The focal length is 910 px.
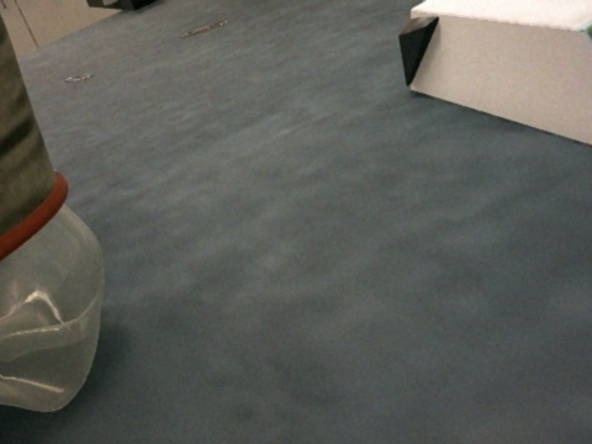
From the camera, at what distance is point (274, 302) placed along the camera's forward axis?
0.17 meters

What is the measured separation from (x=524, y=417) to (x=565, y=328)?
0.02 metres

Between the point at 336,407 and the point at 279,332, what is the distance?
0.097ft

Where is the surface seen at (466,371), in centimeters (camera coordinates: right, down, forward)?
(2.5, 2.2, 13.2)

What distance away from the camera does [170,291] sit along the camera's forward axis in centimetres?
19.8

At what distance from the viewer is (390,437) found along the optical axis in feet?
0.41

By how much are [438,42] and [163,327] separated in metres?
0.11

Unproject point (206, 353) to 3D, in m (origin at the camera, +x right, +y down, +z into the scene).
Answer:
(-0.016, 0.024, 0.166)

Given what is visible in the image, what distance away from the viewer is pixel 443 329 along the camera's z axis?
14.4 cm

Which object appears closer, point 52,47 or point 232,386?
point 232,386

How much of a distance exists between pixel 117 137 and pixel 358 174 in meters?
0.15

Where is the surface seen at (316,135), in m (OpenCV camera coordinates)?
(0.006, -0.025, 0.259)

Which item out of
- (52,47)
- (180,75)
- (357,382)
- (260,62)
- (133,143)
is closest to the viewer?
(357,382)

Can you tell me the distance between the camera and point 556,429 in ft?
0.38

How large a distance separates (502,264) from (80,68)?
436 millimetres

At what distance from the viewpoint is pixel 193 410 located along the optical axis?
15.0 cm

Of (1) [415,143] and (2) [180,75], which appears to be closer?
(1) [415,143]

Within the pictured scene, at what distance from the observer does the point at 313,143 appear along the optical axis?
0.25 m

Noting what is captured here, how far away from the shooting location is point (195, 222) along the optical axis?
231 mm

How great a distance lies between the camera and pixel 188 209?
242 millimetres

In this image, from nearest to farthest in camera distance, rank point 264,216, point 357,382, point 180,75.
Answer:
point 357,382
point 264,216
point 180,75

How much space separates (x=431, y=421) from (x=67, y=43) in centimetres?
61.7
